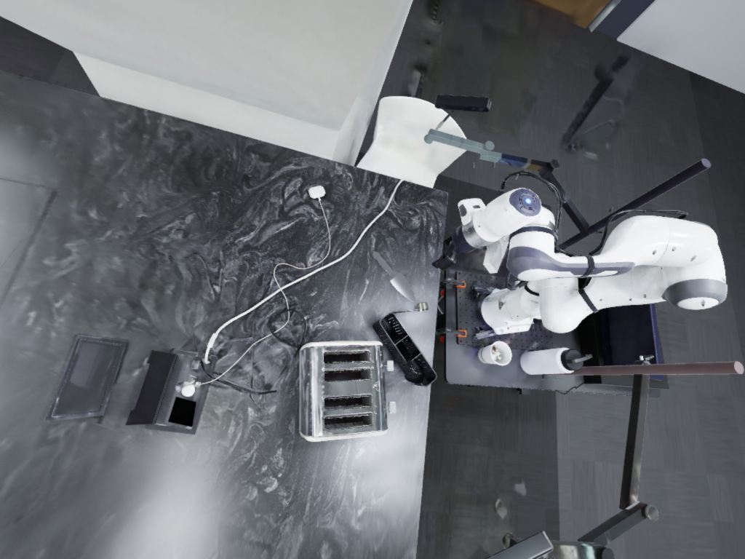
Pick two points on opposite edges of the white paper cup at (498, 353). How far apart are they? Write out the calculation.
Real span ~ 12.5 cm
Opposite edges: (478, 353), (511, 353)
Span in the image = 511 - 478 = 33 px
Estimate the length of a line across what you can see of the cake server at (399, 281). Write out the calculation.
Real span ~ 23.5 cm
Opposite edges: (375, 251), (414, 301)
Span in the image = sqrt((414 - 375)**2 + (301 - 251)**2) = 63 px
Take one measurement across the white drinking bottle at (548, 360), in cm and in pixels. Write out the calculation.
Real span ~ 27.4 cm
Opposite edges: (520, 362), (589, 359)
Span in the image = sqrt((589 - 520)**2 + (362 - 359)**2) = 69 px
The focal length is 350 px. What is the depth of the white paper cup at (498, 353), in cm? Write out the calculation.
Distance = focal length * real span / span in the image = 350 * 12.5 / 33 = 132.6 cm
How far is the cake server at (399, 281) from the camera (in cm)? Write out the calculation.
Distance = focal length * real span / span in the image = 350 * 23.5 / 63 = 130.6 cm
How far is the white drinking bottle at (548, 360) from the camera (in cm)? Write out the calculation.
Distance = focal length * real span / span in the image = 350 * 27.4 / 69 = 139.0 cm
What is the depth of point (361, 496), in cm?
107.6
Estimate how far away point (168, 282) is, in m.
1.10
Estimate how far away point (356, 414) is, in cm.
96.9
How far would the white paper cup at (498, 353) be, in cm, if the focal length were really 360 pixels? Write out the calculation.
Distance = focal length * real span / span in the image = 360 * 12.5 / 33 = 136.4 cm
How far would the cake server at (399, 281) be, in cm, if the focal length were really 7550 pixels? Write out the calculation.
Distance = focal length * real span / span in the image = 7550 * 23.5 / 63 = 2816.3 cm
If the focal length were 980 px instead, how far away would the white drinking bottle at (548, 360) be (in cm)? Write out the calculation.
Distance = focal length * real span / span in the image = 980 * 27.4 / 69 = 389.2 cm
